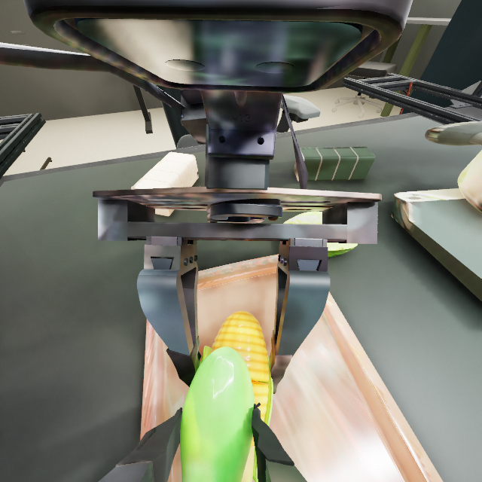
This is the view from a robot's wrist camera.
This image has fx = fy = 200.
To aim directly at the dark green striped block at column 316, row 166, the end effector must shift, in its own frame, up.
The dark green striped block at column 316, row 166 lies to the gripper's right.
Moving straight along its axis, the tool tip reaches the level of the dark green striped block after 20cm.
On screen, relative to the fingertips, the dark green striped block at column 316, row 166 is higher.
